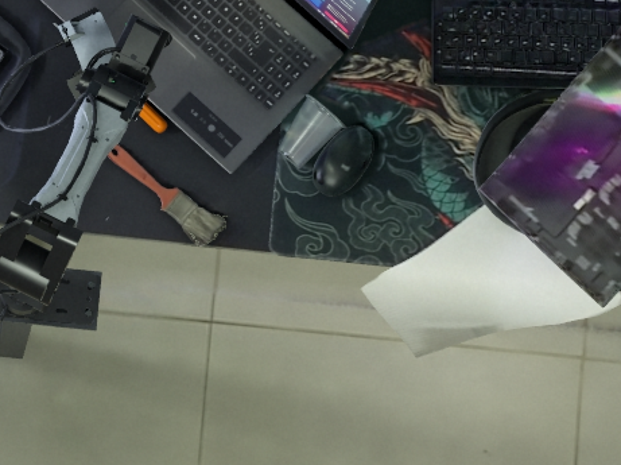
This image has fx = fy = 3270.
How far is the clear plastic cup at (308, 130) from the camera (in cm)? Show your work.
Physical size ≈ 8.7 cm
Endpoints: (285, 157), (327, 109)
Size in pixels = √((327 - 285)² + (157 - 109)²) = 64 px
Distance = focal length · physical size / size in pixels = 3270 · 8.7 / 64 = 444.5 cm
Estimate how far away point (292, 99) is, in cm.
446.7
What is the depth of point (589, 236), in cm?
439.8
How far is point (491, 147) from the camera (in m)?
4.466
